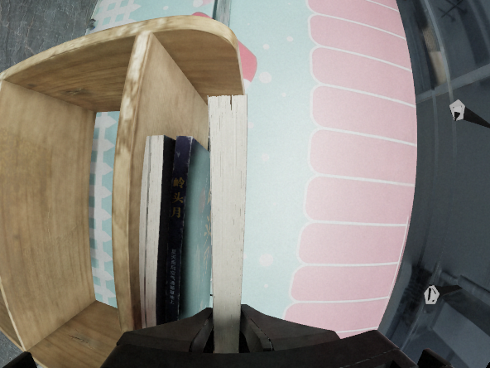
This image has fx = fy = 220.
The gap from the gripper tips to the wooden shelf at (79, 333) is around 33.1 centimetres.
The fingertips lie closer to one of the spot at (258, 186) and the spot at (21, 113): the spot at (21, 113).
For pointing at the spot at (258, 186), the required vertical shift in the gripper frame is up.
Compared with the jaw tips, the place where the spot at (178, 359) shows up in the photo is lower.
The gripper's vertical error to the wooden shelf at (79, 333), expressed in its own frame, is 16.8 centimetres down.
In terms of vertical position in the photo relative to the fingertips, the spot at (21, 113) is further up.
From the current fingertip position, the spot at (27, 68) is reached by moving 19.9 centimetres left, 19.1 centimetres up and 1.8 centimetres forward.
